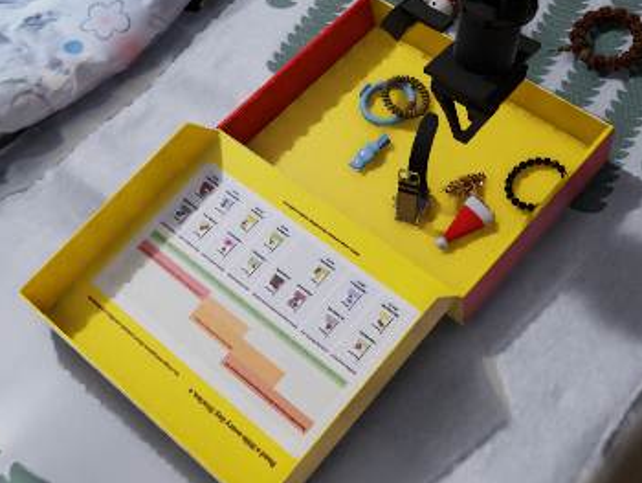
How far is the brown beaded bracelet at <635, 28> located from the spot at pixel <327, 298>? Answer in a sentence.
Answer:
The actual distance between the brown beaded bracelet at <635, 28> and the spot at pixel <327, 298> is close to 51.5 cm.
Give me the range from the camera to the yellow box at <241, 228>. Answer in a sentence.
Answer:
The camera's distance to the yellow box at <241, 228> comes out to 101.9 cm.
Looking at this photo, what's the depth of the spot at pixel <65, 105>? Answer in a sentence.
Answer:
In this image, the depth of the spot at pixel <65, 105> is roughly 116.9 cm.
